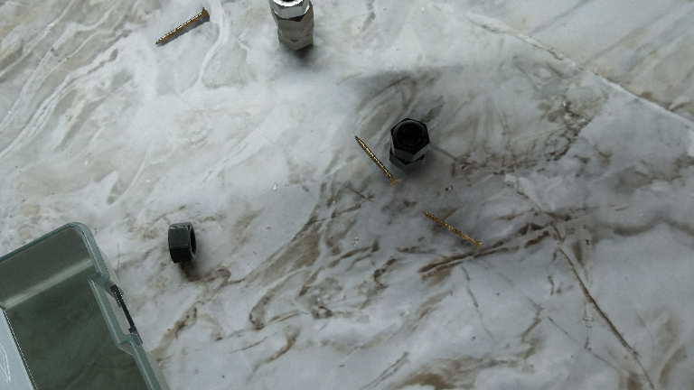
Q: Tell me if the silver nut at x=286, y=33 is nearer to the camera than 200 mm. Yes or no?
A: no
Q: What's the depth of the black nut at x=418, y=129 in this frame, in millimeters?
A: 447 mm
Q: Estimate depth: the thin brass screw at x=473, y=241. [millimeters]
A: 441 mm
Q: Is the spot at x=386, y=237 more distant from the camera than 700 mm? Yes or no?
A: no
